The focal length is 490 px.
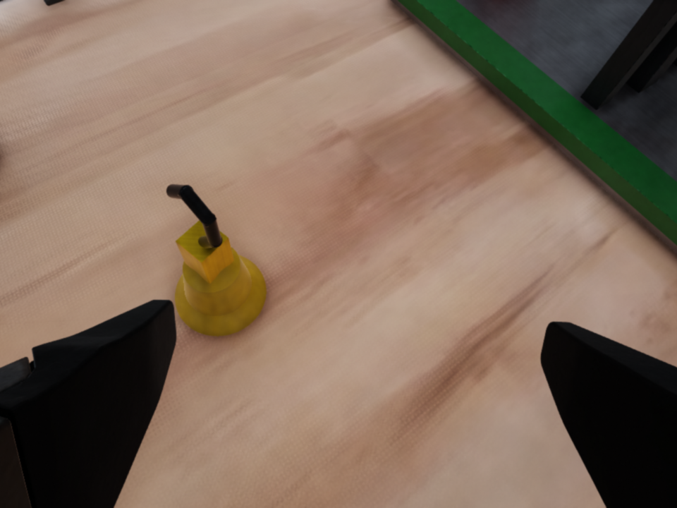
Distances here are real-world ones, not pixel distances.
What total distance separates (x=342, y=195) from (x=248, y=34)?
0.373 ft

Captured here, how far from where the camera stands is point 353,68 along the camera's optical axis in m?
0.26

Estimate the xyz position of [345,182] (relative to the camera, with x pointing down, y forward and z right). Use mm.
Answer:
(-32, 222, 3)

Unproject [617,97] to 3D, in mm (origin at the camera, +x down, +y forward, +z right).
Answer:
(-75, 239, 133)

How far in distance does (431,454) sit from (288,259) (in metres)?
0.09

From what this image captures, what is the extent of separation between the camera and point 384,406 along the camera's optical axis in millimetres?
177

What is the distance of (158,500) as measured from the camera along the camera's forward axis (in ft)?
0.52

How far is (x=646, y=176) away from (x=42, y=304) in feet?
0.83

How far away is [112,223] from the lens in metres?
0.20

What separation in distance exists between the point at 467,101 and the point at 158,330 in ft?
0.68

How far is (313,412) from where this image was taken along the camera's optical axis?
0.17 m

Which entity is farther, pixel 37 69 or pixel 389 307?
pixel 37 69

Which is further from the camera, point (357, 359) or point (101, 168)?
point (101, 168)

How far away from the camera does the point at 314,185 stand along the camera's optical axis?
22.0 cm

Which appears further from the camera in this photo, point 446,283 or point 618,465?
point 446,283

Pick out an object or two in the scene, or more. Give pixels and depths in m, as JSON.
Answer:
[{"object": "bell", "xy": [235, 300], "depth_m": 0.177}]

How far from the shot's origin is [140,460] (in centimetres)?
16.3

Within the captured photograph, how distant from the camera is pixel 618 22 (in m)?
0.27
